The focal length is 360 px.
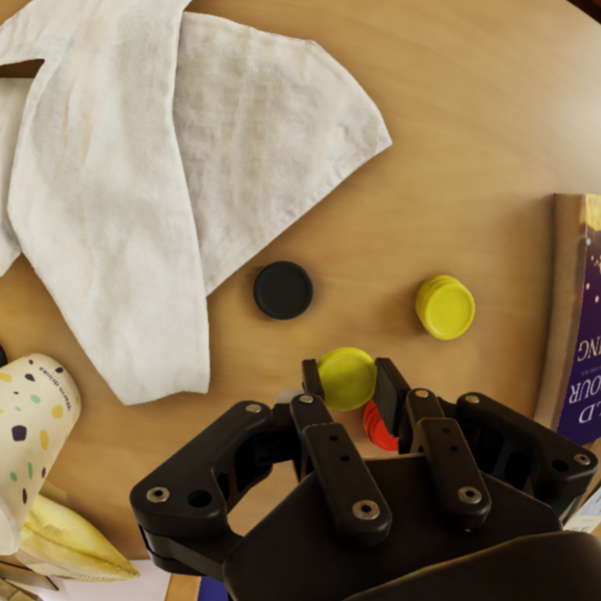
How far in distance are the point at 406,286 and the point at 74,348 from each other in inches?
8.15

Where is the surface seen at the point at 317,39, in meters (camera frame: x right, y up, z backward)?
(0.011, 0.142, -0.161)

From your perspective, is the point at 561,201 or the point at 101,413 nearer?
the point at 561,201

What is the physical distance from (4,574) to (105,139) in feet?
1.79

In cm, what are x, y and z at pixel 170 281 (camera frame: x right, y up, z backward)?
(-6.5, 1.0, -17.2)

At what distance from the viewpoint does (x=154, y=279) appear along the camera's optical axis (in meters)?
0.17

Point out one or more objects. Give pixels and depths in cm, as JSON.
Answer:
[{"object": "yellow disc", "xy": [342, 369], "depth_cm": 16.3}, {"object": "yellow bag", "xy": [50, 522], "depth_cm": 20.5}, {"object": "white cloth", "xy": [83, 184], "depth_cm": 14.6}, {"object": "stapler", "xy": [30, 600], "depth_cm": 22.1}]

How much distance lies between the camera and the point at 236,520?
0.781 feet

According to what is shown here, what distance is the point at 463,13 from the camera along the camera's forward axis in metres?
0.16

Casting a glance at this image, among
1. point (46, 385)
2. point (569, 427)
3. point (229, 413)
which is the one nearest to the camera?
point (229, 413)

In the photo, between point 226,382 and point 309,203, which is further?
point 226,382

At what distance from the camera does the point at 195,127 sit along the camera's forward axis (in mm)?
161

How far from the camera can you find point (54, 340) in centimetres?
19.5

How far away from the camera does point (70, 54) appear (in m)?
0.13

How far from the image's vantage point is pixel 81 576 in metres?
0.20

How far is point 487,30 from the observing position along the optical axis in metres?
0.16

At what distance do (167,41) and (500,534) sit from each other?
221mm

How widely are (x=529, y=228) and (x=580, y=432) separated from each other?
160 millimetres
